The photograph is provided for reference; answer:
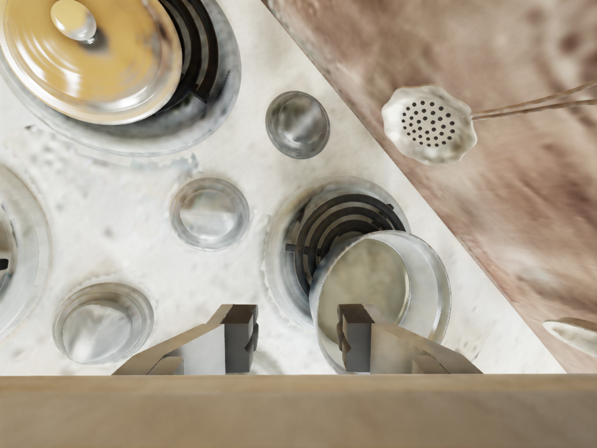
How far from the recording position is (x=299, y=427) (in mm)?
27

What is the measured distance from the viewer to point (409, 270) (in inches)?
6.05

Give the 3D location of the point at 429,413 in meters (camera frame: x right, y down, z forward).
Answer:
(0.019, 0.027, 0.029)

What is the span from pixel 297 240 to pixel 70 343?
14.1 cm

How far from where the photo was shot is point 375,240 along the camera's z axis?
147mm

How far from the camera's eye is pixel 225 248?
0.458 feet

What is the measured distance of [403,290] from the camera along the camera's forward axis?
15.6cm

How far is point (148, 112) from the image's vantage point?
114 millimetres

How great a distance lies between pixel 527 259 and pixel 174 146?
0.273 meters

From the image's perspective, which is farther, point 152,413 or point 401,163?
point 401,163

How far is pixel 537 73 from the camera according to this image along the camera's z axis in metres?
0.083

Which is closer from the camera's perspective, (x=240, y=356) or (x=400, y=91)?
(x=240, y=356)

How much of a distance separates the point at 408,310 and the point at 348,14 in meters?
0.197

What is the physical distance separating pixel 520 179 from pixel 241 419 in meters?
0.174

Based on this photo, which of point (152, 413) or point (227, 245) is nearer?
point (152, 413)

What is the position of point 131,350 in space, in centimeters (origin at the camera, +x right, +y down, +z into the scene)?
(-10.4, 7.9, 12.5)

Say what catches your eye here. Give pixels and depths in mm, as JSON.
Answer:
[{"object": "slotted skimmer", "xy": [428, 139], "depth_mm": 115}]

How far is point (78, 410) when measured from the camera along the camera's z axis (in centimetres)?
2.9
